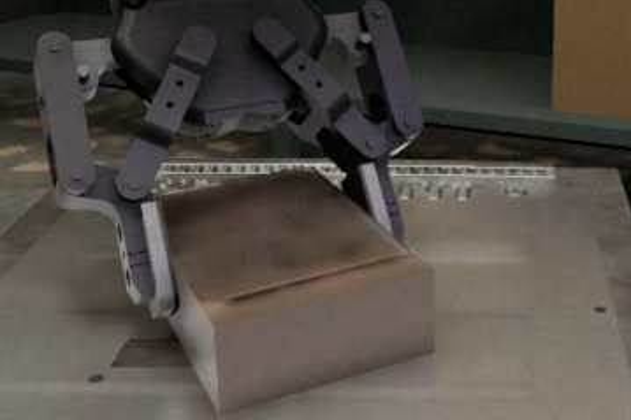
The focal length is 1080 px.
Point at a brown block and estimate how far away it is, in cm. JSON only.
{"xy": [299, 271], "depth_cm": 36.1}
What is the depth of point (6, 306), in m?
0.41
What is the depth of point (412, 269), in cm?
36.2
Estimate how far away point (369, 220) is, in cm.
40.2
